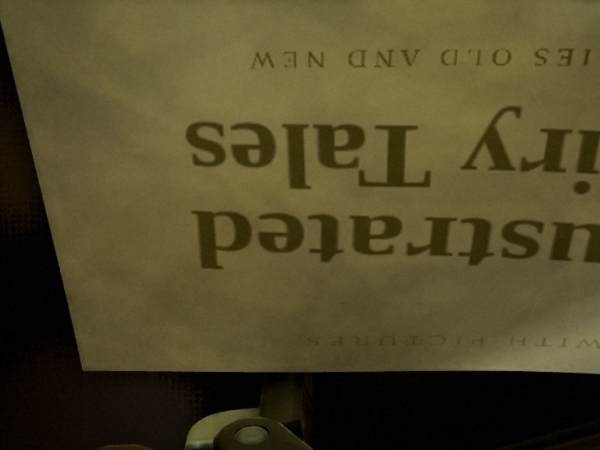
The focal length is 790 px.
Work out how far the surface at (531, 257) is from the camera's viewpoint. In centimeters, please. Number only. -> 12.2
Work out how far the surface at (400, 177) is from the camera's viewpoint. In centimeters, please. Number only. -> 11.5
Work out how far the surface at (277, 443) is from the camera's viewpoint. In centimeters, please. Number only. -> 11.4
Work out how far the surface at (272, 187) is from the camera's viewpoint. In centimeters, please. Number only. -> 11.7
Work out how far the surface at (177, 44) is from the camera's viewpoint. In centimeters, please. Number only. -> 10.5
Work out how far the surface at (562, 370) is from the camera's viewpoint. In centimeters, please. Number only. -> 13.4
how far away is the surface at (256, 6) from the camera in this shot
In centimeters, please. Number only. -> 10.2
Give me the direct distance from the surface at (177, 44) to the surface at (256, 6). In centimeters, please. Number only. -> 1.2
